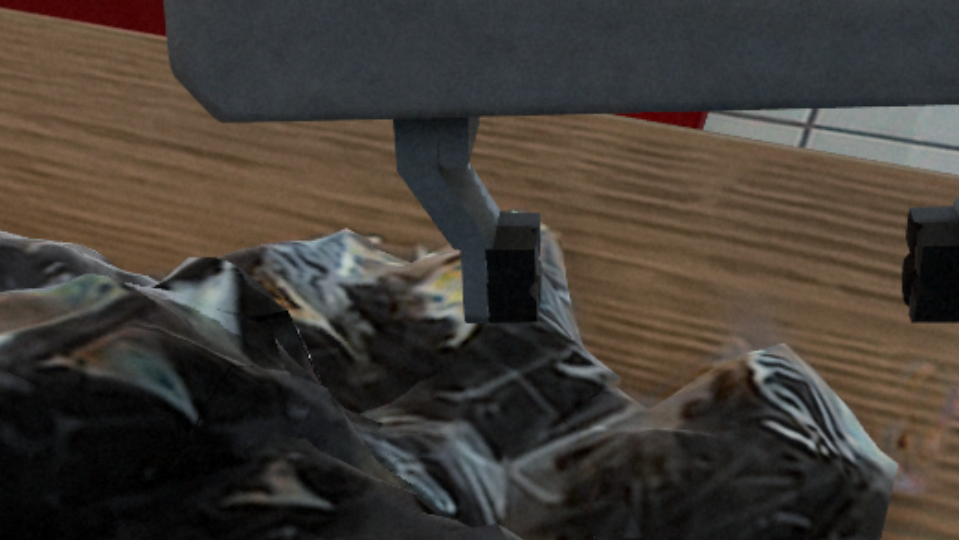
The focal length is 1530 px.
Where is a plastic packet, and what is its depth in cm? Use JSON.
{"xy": [726, 445], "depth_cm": 32.5}
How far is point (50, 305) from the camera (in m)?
0.283
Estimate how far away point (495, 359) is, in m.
0.353
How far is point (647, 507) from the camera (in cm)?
32.1
